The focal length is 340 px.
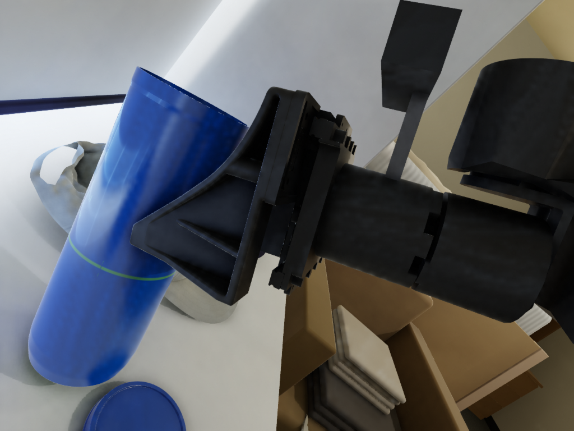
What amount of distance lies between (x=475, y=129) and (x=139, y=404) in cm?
29.7

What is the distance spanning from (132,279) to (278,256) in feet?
0.329

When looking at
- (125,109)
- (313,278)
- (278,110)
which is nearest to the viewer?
(278,110)

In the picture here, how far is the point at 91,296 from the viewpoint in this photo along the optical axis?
0.691ft

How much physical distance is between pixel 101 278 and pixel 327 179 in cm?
14.9

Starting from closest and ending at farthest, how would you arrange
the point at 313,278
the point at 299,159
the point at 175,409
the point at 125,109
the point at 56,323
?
1. the point at 299,159
2. the point at 125,109
3. the point at 56,323
4. the point at 175,409
5. the point at 313,278

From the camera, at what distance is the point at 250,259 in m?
0.164

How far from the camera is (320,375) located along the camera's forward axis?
101.2 centimetres

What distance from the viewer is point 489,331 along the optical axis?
62.47 inches

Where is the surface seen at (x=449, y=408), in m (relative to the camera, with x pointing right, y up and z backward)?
(0.515, -0.610, -1.085)

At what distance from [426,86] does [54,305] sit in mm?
250

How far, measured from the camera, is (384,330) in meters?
1.455

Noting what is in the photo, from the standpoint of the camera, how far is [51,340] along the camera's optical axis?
0.219m

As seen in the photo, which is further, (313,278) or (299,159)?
(313,278)

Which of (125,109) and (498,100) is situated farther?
(125,109)

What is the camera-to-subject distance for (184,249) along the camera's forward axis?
18.5 centimetres

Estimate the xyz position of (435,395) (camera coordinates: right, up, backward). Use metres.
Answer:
(0.492, -0.596, -1.140)

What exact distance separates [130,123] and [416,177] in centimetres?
137.8

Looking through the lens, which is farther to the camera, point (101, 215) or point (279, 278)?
point (101, 215)

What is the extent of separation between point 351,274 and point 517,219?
4.041 feet

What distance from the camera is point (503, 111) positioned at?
155 mm

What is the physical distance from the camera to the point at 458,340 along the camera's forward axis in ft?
5.282

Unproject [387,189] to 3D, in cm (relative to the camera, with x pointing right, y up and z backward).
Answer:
(5.1, 1.3, -17.5)
